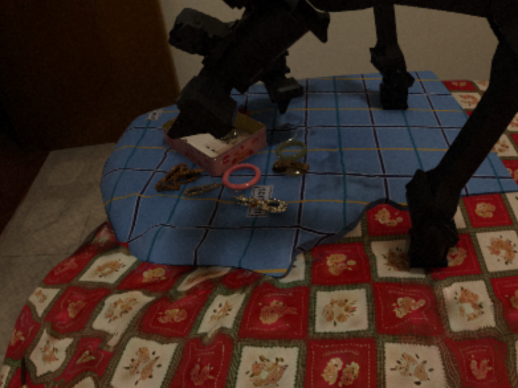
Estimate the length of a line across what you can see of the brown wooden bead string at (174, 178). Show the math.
Real size ≈ 8.8 cm
Edge pixels: (156, 189), (193, 168)
Size in the image = √((193 - 156)² + (189 - 168)²) = 43 px
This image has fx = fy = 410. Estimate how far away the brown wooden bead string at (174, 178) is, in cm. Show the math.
Distance from the camera = focal length × real size / size in the image = 410 × 8.8 / 43 = 83.9 cm
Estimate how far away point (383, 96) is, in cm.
92.9
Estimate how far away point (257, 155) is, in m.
0.880
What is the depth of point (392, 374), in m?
0.479
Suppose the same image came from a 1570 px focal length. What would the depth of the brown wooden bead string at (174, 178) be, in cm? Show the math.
Distance from the camera = focal length × real size / size in the image = 1570 × 8.8 / 43 = 321.3 cm
